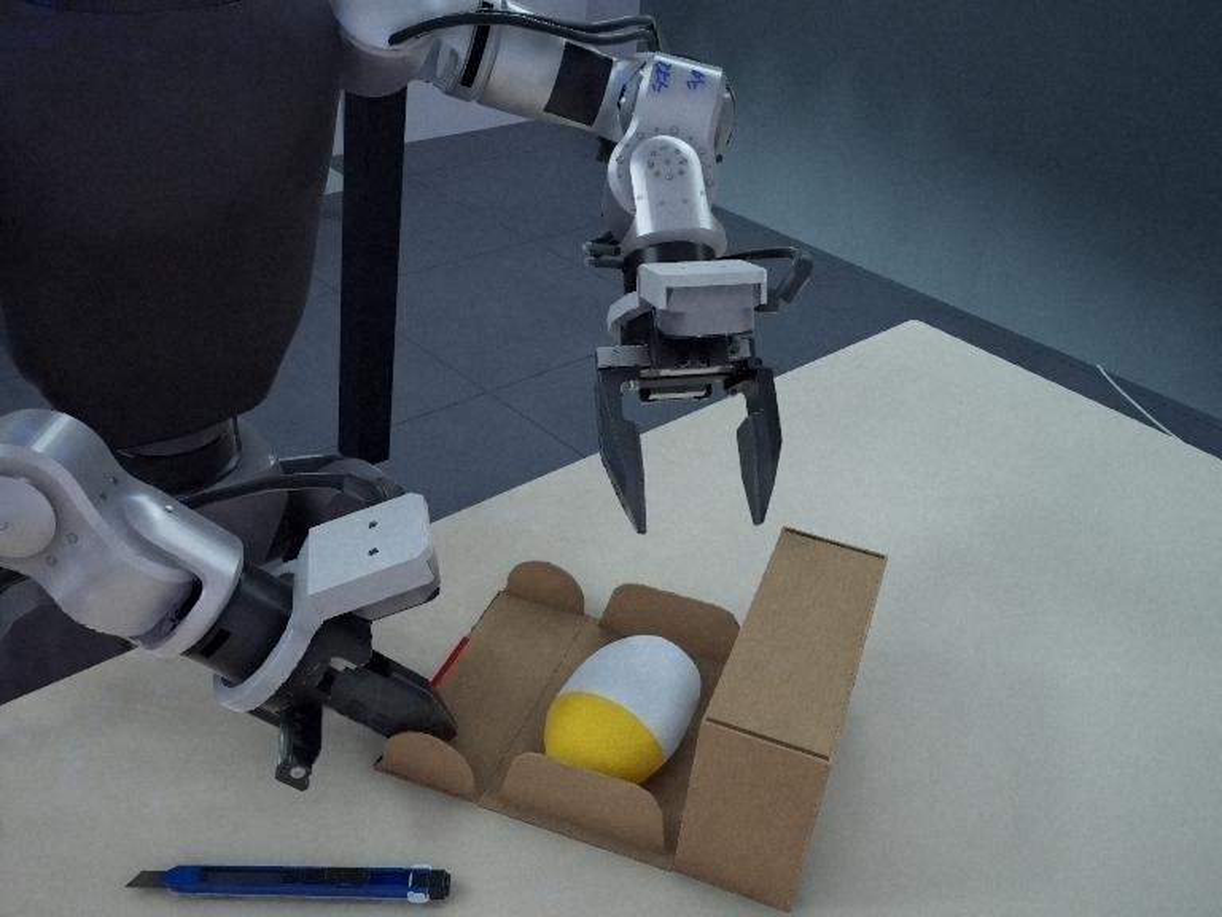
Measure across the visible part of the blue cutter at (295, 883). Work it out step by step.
Actual span ≈ 13.7 cm
Edge pixels: (129, 883), (450, 883)
Span in pixels = 450 − 129 = 321 px
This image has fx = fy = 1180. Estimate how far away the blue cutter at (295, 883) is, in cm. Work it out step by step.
Distance from the camera = focal length × actual span ÷ span in pixels = 1180 × 13.7 ÷ 321 = 50.4 cm
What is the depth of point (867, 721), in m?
0.622
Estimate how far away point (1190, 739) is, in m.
0.627
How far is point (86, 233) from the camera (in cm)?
61.3
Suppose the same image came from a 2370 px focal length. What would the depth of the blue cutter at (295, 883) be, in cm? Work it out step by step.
Distance from the camera = focal length × actual span ÷ span in pixels = 2370 × 13.7 ÷ 321 = 101.1 cm
